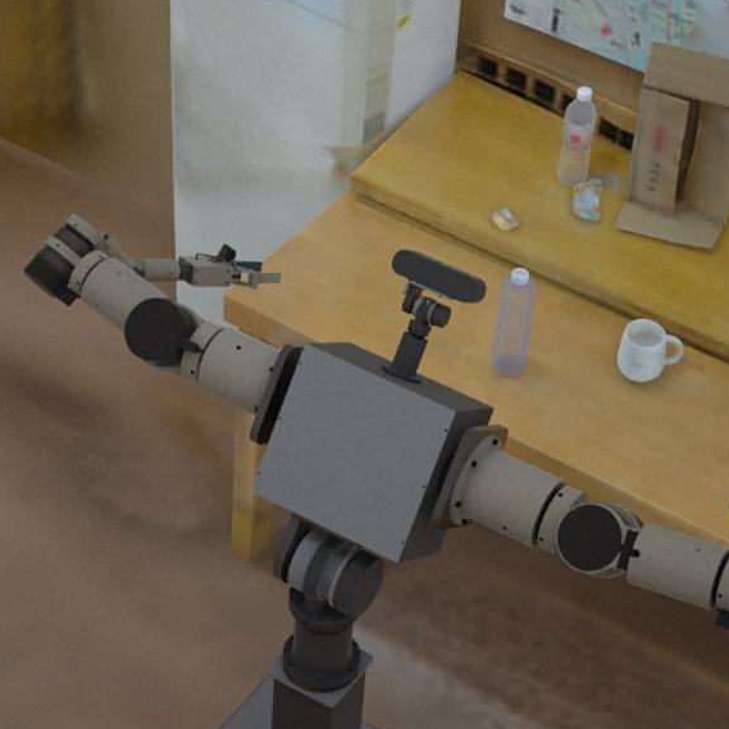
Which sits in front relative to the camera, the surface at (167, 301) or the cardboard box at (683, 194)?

the surface at (167, 301)

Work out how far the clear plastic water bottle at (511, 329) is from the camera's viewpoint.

4.47 metres

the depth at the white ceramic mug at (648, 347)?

4.47 metres

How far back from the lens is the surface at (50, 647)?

4.92 metres

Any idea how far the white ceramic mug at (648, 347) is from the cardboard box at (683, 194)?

0.54 metres

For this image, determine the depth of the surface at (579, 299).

4.74 metres

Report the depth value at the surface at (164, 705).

4.82 metres

